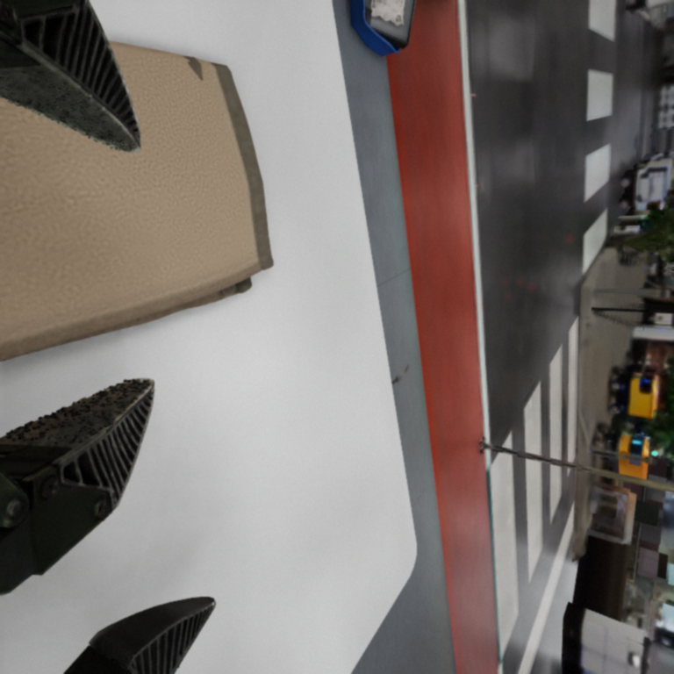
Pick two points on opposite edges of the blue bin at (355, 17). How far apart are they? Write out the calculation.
Physical span: about 24.7 cm
Opposite edges: (350, 2), (387, 54)
Span in the image = sqrt((387 - 350)^2 + (54 - 2)^2) = 64 px
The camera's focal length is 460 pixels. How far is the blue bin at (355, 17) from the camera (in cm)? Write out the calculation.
Distance from the camera = focal length * physical span / span in the image = 460 * 24.7 / 64 = 177.5 cm
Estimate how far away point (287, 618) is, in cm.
48.0
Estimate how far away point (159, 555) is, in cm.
35.0
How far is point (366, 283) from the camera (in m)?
0.538
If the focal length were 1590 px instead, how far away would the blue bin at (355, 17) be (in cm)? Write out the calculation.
Distance from the camera = focal length * physical span / span in the image = 1590 * 24.7 / 64 = 613.6 cm
